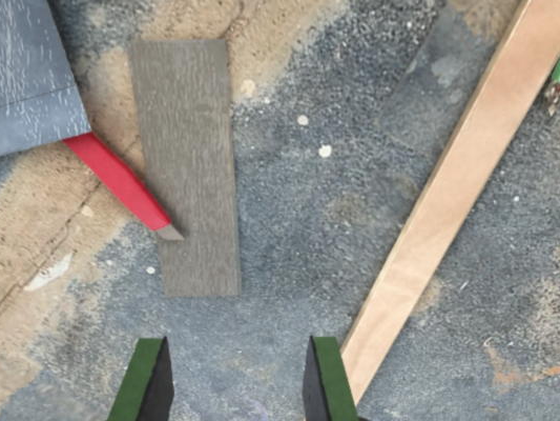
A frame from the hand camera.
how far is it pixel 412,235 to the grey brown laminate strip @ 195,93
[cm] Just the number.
19.3
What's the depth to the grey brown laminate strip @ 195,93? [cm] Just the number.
25.5
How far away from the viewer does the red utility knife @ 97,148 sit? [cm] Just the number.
25.7
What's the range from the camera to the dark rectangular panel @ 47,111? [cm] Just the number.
23.4
